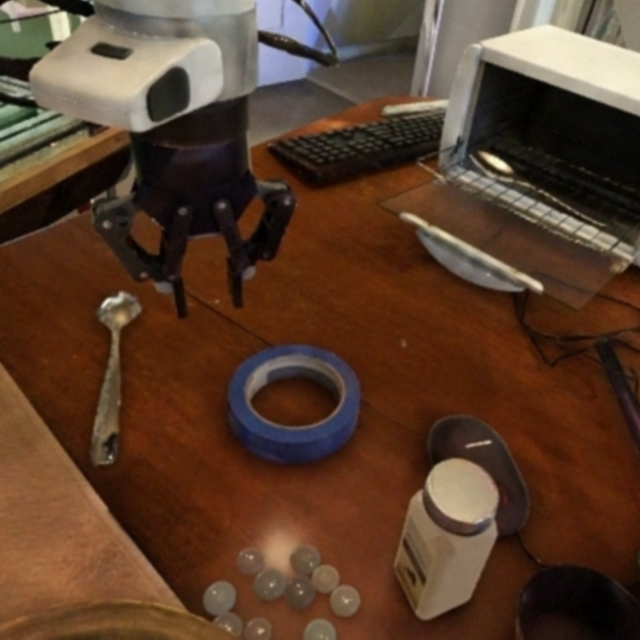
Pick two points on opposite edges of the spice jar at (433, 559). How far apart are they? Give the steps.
Real span ≈ 5.3 cm
Edge pixels: (399, 545), (478, 577)
Apparent span = √((478 − 399)² + (577 − 545)²) = 85 px
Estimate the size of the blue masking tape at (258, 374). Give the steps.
Real span ≈ 10.4 cm
Edge pixels: (228, 404), (360, 404)
Apparent span = 360 − 228 = 132 px
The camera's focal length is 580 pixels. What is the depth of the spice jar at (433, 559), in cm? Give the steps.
Depth = focal length × real span ÷ apparent span = 580 × 5.3 ÷ 85 = 36.2 cm
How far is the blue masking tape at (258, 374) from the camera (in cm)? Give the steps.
Depth = focal length × real span ÷ apparent span = 580 × 10.4 ÷ 132 = 45.7 cm
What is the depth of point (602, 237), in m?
0.739
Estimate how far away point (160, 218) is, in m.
0.397
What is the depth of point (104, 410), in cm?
46.4
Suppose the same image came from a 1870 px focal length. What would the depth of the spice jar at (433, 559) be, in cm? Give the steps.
Depth = focal length × real span ÷ apparent span = 1870 × 5.3 ÷ 85 = 116.6 cm
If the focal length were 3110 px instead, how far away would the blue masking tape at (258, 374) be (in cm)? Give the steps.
Depth = focal length × real span ÷ apparent span = 3110 × 10.4 ÷ 132 = 245.0 cm
